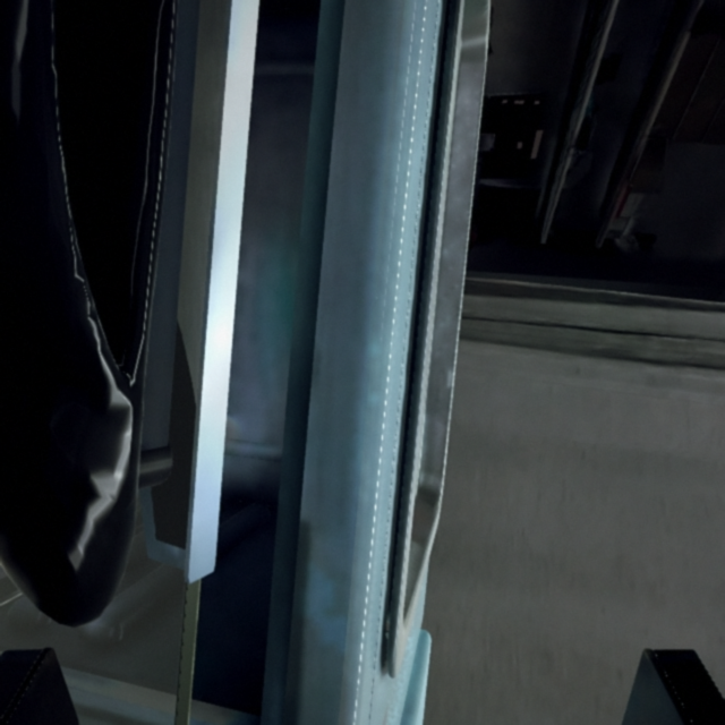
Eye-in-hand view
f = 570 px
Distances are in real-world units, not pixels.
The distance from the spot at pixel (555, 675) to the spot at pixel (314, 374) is 105.6 centimeters.
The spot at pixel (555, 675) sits 95.9 centimeters from the camera.
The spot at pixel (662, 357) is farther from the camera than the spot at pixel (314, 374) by 112.3 centimeters.
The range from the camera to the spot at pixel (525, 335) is 129.0 centimeters.
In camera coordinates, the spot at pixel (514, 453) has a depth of 116.0 centimeters.
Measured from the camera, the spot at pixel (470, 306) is 132.5 centimeters away.
